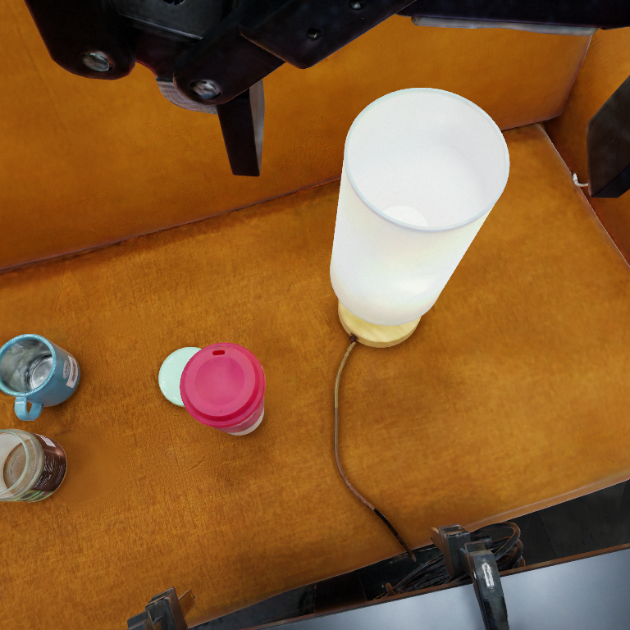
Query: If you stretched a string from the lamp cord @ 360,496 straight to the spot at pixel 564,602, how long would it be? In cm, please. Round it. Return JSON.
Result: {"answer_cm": 34}
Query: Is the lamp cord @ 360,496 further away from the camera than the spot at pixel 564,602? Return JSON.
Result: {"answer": true}
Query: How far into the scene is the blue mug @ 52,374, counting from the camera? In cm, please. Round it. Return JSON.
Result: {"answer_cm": 76}
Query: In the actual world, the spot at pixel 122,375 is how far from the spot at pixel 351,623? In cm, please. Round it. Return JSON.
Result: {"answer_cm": 50}
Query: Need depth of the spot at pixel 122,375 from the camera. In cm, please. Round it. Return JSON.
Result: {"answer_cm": 84}
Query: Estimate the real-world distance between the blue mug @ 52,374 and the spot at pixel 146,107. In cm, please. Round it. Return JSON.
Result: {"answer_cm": 36}
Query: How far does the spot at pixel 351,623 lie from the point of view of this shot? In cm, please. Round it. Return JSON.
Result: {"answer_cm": 47}
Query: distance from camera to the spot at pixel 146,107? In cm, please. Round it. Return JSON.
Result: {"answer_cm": 73}
